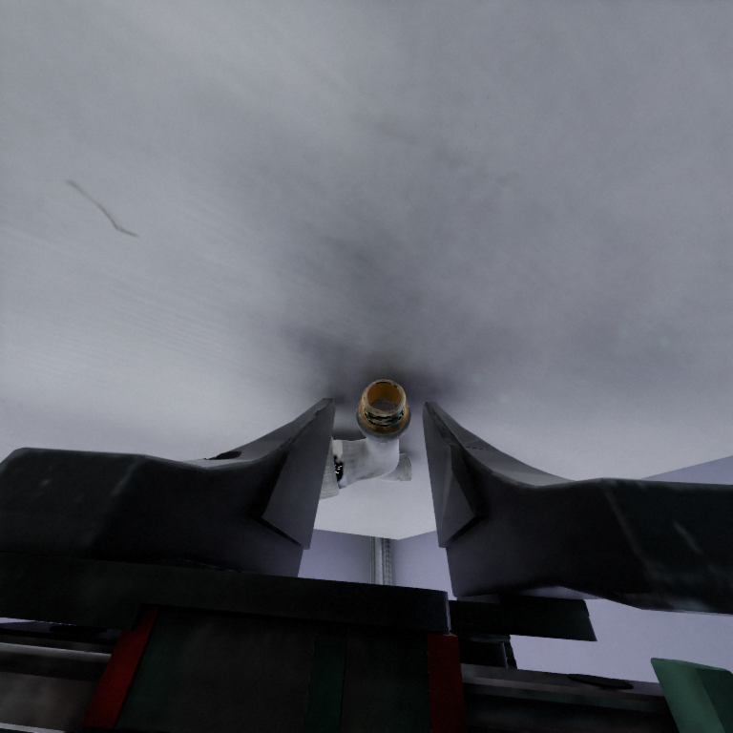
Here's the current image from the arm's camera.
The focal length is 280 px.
1. How much further from the lens than the point at (342, 225) is the point at (215, 317)? Round it.
1 in
2. How much further from the lens than the point at (244, 283) is the point at (570, 644)? Round it.
6 in
3. The point at (424, 113) is less than 2 in from camera, true? Reply YES or NO.
NO
4. Range to the point at (134, 275)? Round it.
4 in
5. Based on this photo, what's the distance between the point at (266, 109) and the point at (134, 275)? Round it.
3 in
